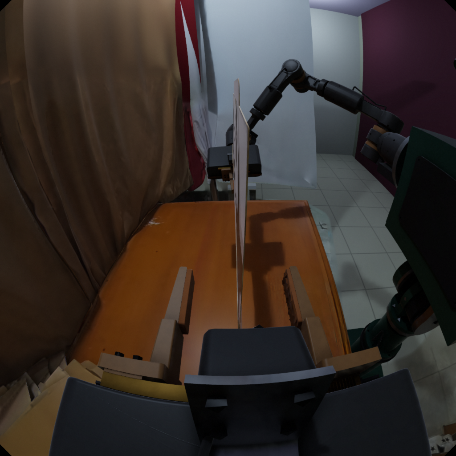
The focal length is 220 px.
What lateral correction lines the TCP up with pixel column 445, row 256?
13.3 in to the right, more or less.

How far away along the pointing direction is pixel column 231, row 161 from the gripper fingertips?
Pixel column 231, row 161 is 16.2 in ahead.

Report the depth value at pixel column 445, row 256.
Somewhere near 8.5 in.

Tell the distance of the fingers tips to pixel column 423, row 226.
roughly 14.9 in

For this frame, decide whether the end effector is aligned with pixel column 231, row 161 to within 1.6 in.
No.

